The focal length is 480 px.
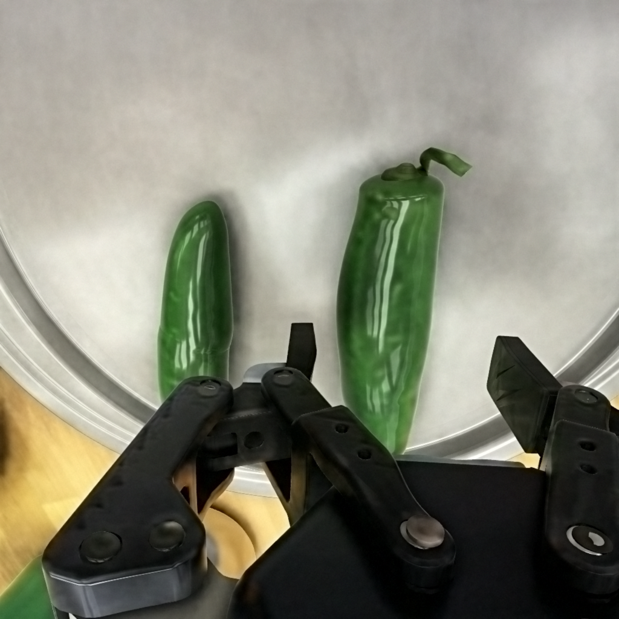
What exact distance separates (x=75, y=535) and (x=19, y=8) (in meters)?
0.197

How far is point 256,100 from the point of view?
19.2cm

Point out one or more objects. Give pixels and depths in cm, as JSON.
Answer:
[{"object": "dark green pepper", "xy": [184, 315], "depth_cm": 19.8}]

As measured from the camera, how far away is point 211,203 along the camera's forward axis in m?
0.195

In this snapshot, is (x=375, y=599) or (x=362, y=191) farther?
(x=362, y=191)

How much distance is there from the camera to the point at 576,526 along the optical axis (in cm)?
7.7

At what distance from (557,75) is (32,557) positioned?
1.218 ft

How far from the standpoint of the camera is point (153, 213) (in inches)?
8.26

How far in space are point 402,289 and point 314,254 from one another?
0.049 meters

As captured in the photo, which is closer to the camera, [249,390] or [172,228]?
[249,390]

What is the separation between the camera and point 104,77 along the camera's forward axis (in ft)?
0.626

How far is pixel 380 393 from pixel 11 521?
0.781 ft

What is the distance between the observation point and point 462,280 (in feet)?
0.706

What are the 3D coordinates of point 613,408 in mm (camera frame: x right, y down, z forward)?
(81, 26, 129)

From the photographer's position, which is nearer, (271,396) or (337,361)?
(271,396)

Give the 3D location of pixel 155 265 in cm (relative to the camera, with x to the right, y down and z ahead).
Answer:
(-7.0, -2.0, 21.8)

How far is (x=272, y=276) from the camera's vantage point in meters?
0.218

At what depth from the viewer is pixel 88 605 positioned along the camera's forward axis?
2.80 inches
